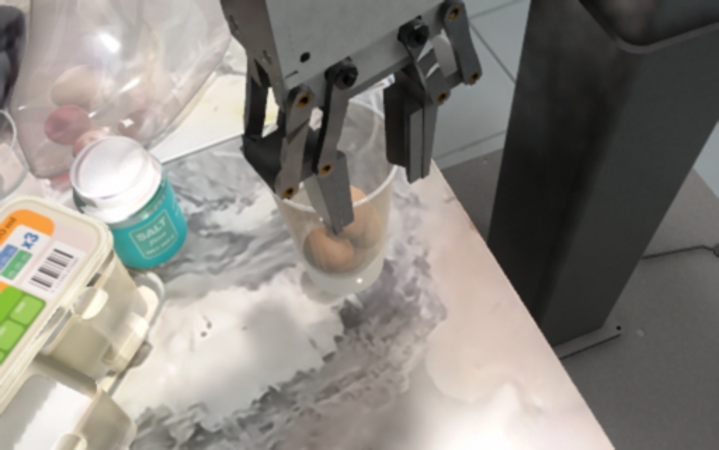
- Tell me the distance from the viewpoint to the surface at (695, 41).
(a) 301 millimeters (b) 1427 millimeters (c) 506 millimeters (d) 850 millimeters
- c
- Tell me the distance from the viewpoint to the surface at (14, 73).
(a) 627 millimeters (b) 332 millimeters
- a
- Tell me the distance from the viewpoint to the surface at (556, 124).
(a) 630 millimeters (b) 1095 millimeters (c) 1903 millimeters
- a
- Tell me the distance from the viewpoint to the surface at (544, 332).
(a) 462 millimeters (b) 3517 millimeters (c) 1788 millimeters (d) 909 millimeters
- d
- Tell me the distance from the viewpoint to the surface at (246, 128).
(a) 153 millimeters (b) 40 millimeters (c) 298 millimeters (d) 78 millimeters
- c
- Tell me the distance from the viewpoint to the surface at (400, 56).
(a) 75 millimeters (b) 561 millimeters (c) 147 millimeters (d) 287 millimeters
- d
- distance from camera to the surface at (513, 383)?
(a) 465 millimeters (b) 326 millimeters
- a
- Checking: how far is the surface at (556, 124) from the surface at (513, 383)?
(a) 185 millimeters (b) 129 millimeters (c) 267 millimeters (d) 385 millimeters
- c
